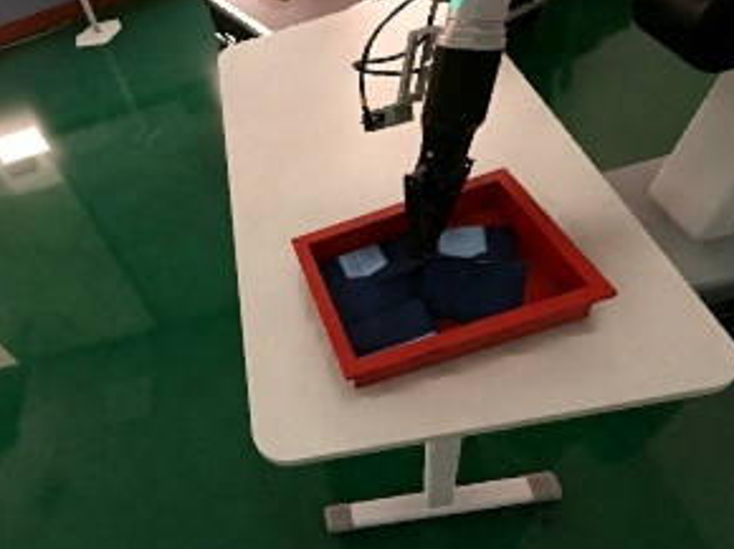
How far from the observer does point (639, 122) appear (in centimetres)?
226.1

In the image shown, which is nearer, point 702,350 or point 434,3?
point 434,3

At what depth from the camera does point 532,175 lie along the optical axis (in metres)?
1.01

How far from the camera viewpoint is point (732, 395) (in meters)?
1.53

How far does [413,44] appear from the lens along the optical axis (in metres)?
0.66

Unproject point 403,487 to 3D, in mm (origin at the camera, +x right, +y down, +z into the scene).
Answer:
(70, 548, 1381)

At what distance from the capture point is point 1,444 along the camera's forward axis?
1487 millimetres

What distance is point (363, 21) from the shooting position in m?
1.45

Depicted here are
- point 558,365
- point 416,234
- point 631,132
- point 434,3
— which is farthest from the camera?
point 631,132

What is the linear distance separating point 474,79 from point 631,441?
114.6cm

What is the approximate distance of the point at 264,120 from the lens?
3.986ft

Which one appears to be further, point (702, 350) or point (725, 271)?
point (725, 271)

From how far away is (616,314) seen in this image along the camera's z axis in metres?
0.81

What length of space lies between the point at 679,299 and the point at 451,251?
0.29m

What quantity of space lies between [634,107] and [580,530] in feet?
5.25

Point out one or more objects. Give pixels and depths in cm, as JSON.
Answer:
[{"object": "red container", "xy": [565, 277], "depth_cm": 81.3}]

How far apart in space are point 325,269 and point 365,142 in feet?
1.13

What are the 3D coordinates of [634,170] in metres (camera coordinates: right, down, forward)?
(0.666, -0.260, 1.724)
